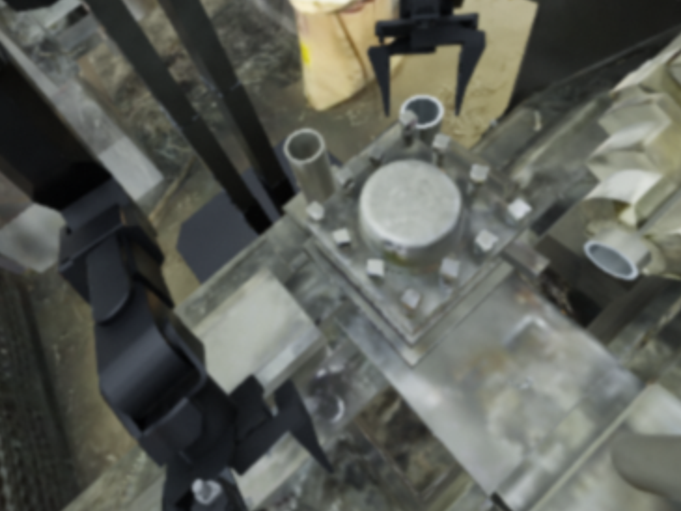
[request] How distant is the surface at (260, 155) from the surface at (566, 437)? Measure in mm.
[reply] 673
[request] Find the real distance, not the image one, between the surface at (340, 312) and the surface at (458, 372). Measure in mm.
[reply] 140
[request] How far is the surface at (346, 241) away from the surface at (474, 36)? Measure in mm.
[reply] 246
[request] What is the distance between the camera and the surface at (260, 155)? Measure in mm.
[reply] 889
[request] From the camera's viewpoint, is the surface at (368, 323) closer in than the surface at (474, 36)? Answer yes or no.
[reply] no
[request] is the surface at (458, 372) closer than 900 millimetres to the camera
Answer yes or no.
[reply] yes
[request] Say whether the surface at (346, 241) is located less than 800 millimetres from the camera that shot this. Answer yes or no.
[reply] yes
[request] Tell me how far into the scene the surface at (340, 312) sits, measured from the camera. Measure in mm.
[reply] 558
